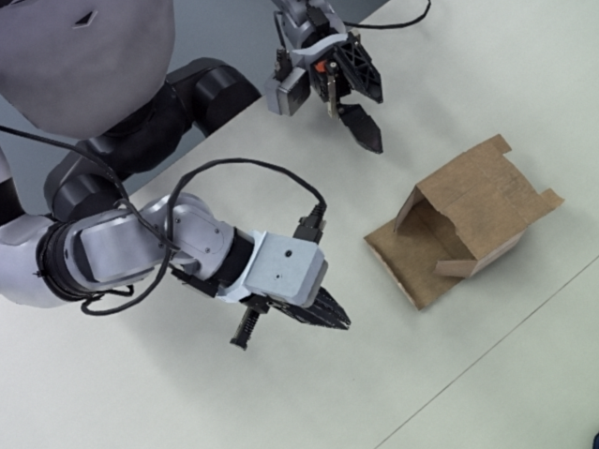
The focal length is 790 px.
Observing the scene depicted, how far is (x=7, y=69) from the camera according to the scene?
0.689 metres

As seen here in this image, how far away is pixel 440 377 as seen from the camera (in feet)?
2.697

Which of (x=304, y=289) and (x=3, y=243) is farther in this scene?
(x=3, y=243)

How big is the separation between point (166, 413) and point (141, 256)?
0.945 feet

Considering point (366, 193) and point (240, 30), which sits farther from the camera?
point (240, 30)

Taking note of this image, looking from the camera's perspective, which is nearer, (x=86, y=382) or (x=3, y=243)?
(x=3, y=243)

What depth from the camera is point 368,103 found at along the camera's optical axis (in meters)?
0.941

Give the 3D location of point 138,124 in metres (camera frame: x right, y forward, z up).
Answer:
(-0.202, 0.992, 0.126)

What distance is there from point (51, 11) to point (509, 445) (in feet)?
1.947

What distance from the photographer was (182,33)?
6.303 ft

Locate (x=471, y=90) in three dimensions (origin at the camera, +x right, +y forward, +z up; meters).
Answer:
(0.201, 0.939, 0.157)

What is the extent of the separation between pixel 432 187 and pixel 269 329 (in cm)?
22.9

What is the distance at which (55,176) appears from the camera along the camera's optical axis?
104.8cm

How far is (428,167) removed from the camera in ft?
2.977

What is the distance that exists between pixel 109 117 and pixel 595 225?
54.8 cm

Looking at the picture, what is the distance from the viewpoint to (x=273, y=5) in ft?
6.341

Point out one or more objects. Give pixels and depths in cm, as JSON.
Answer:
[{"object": "small cardboard box", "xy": [425, 237], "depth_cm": 87.5}]

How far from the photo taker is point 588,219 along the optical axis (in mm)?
873
